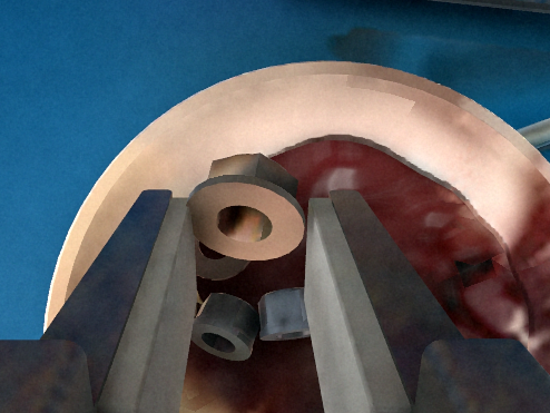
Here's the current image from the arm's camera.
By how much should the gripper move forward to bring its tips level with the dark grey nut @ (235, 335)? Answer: 0.9 inches.
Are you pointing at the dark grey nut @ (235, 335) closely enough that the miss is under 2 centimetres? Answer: No.
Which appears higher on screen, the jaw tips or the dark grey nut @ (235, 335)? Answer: The jaw tips.
